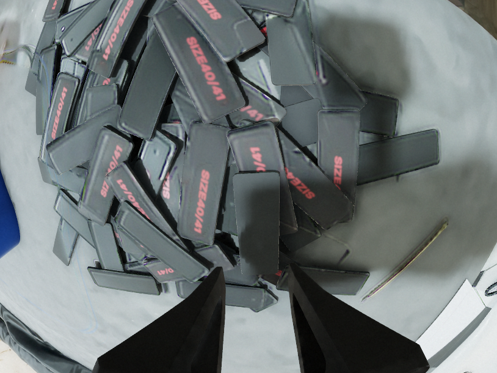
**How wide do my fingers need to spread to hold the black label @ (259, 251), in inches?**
Around 0.9 inches across.

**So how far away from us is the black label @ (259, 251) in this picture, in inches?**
Looks like 5.4 inches.

